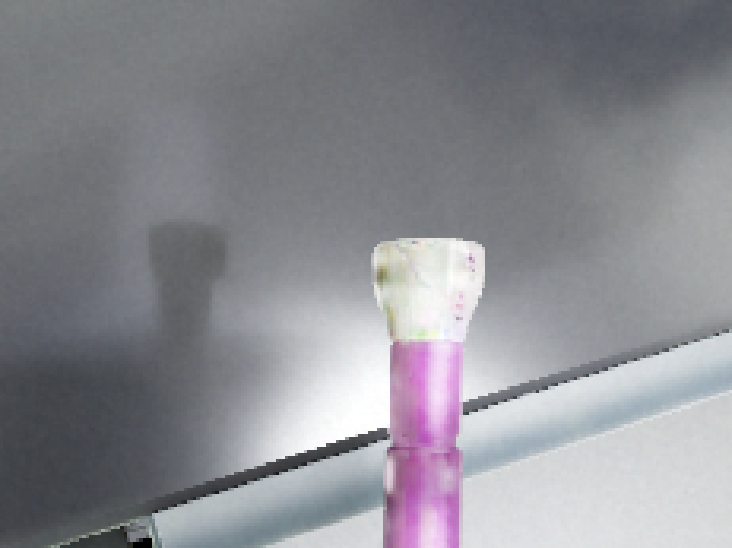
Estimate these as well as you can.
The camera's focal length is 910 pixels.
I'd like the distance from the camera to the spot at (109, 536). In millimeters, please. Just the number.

155

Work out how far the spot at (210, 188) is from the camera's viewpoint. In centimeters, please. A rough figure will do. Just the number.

16

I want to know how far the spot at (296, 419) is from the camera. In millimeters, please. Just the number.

163

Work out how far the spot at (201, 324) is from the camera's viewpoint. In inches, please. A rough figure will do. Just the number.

6

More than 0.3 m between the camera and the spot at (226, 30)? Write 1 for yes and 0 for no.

0

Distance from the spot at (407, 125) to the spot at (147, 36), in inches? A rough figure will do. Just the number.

2

